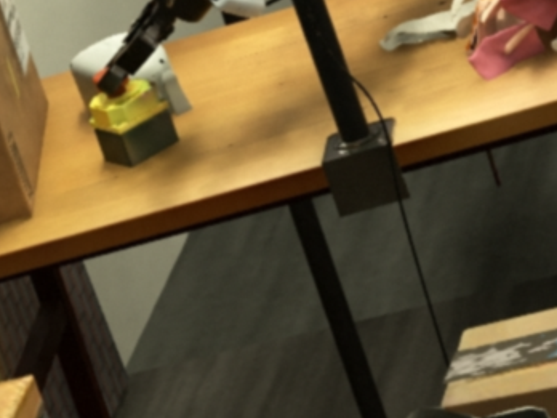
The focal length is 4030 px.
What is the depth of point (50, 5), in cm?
647.6
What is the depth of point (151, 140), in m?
4.485
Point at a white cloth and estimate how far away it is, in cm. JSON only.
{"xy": [421, 32], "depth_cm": 453.0}
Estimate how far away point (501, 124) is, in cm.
423.0
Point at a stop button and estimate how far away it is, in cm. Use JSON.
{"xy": [135, 108], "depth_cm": 447.0}
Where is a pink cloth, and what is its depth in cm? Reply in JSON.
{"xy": [538, 7], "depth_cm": 433.3}
